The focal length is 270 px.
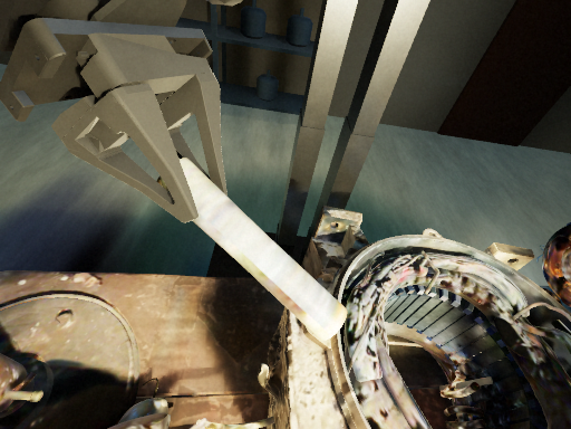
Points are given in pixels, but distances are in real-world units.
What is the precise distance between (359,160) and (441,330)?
32.3cm

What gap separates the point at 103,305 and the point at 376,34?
56.6 centimetres

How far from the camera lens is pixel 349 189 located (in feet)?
1.922

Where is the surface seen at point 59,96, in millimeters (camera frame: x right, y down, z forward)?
(-128, -67, 152)

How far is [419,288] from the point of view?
30.5 centimetres

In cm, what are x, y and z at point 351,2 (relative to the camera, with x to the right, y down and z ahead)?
(8.9, -28.4, 36.1)

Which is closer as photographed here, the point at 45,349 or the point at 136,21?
the point at 136,21

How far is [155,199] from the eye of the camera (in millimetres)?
169

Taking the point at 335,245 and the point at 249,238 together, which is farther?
the point at 335,245

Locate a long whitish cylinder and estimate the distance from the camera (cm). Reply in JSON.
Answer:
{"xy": [291, 291], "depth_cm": 17.4}

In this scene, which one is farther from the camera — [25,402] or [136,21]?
[25,402]

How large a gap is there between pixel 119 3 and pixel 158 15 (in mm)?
24

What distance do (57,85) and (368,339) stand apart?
0.258 m

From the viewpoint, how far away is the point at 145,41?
0.450ft

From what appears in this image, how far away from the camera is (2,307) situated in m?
0.334

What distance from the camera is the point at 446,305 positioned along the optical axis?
308 millimetres

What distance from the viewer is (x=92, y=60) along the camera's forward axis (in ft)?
0.387

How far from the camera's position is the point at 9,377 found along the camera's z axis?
0.774 ft
